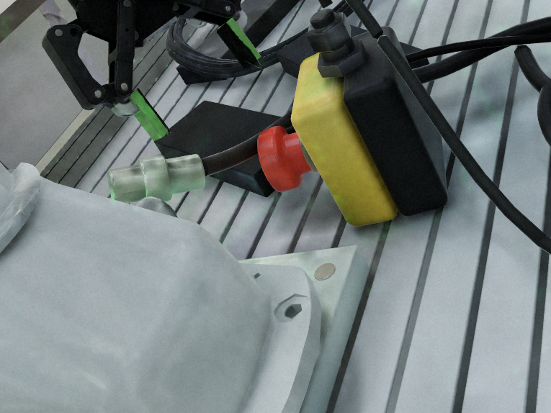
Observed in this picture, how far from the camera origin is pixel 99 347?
0.939ft

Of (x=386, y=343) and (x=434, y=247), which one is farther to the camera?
(x=434, y=247)

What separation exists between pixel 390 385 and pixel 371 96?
0.14 metres

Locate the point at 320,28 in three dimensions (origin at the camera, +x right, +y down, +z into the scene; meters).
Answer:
(0.024, -0.093, 0.399)

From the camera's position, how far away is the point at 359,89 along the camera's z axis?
389mm

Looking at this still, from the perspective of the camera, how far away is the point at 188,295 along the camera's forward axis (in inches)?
12.19

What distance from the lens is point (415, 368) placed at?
13.78 inches

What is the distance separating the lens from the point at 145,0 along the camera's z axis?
538 millimetres

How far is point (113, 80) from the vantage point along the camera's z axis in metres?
0.55

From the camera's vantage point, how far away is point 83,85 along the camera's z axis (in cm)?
51.5

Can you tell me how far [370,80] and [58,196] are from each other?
0.16 meters

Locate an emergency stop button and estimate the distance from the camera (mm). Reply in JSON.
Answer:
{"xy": [385, 140], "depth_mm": 401}

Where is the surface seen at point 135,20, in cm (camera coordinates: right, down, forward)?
(-9.7, -12.9, 52.9)

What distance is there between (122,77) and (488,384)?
1.061 ft

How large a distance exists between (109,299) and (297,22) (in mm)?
509

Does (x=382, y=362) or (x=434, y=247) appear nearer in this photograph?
(x=382, y=362)

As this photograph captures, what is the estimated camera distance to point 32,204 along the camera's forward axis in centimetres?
31.7

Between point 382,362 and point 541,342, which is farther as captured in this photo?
point 382,362
